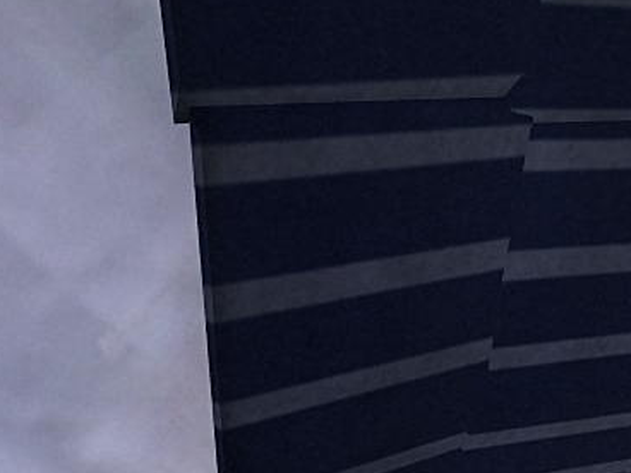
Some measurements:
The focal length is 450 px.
Q1. Of point [511, 281] and point [386, 259], which sits deeper in the scene?
[A] point [511, 281]
[B] point [386, 259]
A1. [A] point [511, 281]

Q2. Along the viewing direction, how far away is point [614, 331]?
[A] 14 centimeters
[B] 36 centimeters
[C] 22 centimeters
A2. [A] 14 centimeters

Q3. Point [234, 470] — depth?
[A] 9 centimeters
[B] 16 centimeters
A3. [A] 9 centimeters

Q4. Point [307, 336] closer than 6 centimeters to the lens?
[A] Yes
[B] No
A4. [B] No

Q5. how far is point [614, 331] from point [511, 281] in real life
[A] 4 centimeters
[B] 2 centimeters
A5. [A] 4 centimeters

Q6. How far into the scene is point [268, 372], counting from the camera?
[A] 17 centimeters
[B] 9 centimeters
[C] 32 centimeters
[D] 58 centimeters
A6. [B] 9 centimeters

